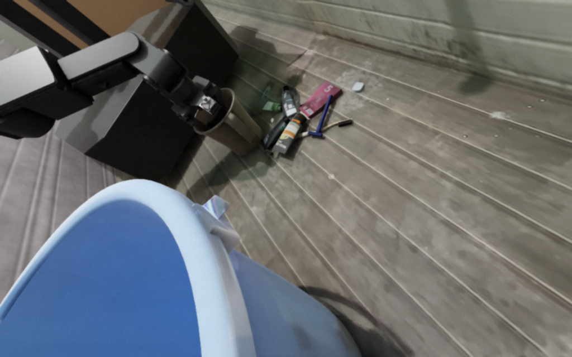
camera range to the beige container @ <239, 126> (cm) ... 62.7
the beige container @ <239, 126>–the blue razor @ <330, 96> distance (cm) ... 23.7
camera proximity the wash gel tube @ <288, 137> vs point <317, 332> ... point <317, 332>
point <184, 303> depth from viewpoint (cm) ... 42.5
